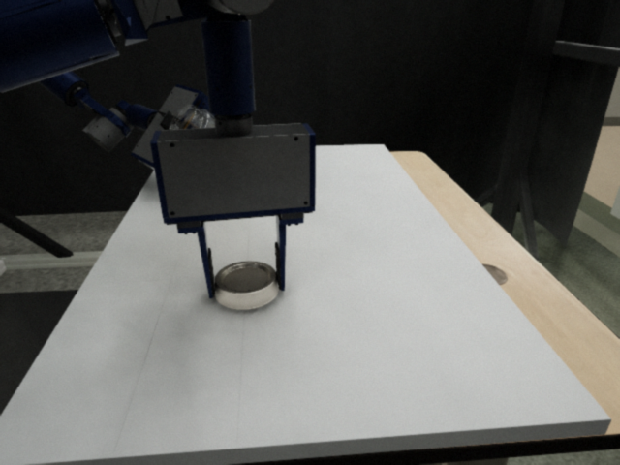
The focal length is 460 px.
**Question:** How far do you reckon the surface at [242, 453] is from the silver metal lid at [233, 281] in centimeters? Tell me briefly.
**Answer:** From the surface at [242, 453] to the silver metal lid at [233, 281] it is 20.5 cm.

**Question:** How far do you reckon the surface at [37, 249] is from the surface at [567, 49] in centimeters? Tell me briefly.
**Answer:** From the surface at [37, 249] to the surface at [567, 49] it is 206.7 cm.

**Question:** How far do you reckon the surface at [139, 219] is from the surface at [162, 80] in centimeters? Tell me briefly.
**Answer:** From the surface at [139, 219] to the surface at [162, 80] it is 106.6 cm.

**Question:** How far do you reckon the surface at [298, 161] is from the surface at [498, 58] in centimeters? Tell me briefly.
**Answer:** From the surface at [298, 161] to the surface at [498, 58] it is 155.2 cm.

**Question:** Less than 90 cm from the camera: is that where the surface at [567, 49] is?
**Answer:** No

